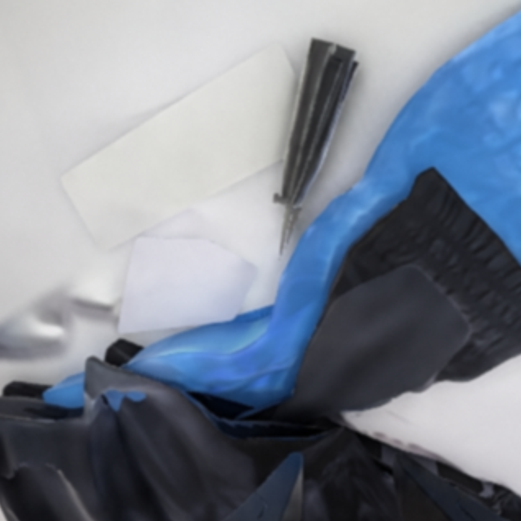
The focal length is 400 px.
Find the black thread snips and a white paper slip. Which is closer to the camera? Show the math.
Black thread snips: pixel (315, 99), depth: about 19.2 cm
White paper slip: pixel (217, 149), depth: about 22.5 cm
Comparison: 19.2 < 22.5
Closer: black thread snips
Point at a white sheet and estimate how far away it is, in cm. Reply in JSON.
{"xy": [194, 287], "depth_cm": 25.0}
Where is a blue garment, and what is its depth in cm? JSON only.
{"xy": [475, 113], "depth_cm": 18.2}
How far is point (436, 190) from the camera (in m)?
0.195
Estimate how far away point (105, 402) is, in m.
0.258
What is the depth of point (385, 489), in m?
0.226
